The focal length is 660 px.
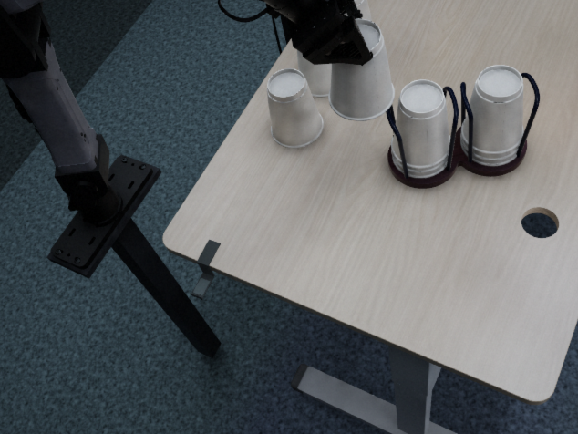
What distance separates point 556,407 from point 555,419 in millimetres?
28

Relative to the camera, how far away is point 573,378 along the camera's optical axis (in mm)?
1432

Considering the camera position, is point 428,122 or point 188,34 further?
point 188,34

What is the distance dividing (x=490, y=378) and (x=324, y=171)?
39.9 cm

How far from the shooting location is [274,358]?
1566 millimetres

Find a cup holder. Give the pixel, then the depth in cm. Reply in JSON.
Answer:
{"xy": [460, 158], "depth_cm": 99.3}

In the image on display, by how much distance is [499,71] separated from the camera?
90.0 cm

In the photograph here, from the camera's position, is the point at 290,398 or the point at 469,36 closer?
the point at 469,36

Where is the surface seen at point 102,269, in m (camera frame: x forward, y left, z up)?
(1.773, 0.504, -0.142)

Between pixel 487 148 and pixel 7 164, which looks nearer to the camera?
pixel 487 148

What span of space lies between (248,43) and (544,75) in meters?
1.236

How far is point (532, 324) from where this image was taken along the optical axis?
861 millimetres

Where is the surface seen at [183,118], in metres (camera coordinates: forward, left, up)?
(2.002, 0.322, 0.299)

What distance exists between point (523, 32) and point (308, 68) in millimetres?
377

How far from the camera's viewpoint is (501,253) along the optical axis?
0.919 m

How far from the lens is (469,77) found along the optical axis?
1087 mm

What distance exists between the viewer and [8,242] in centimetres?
187.0

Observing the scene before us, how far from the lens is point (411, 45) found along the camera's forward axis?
45.07 inches
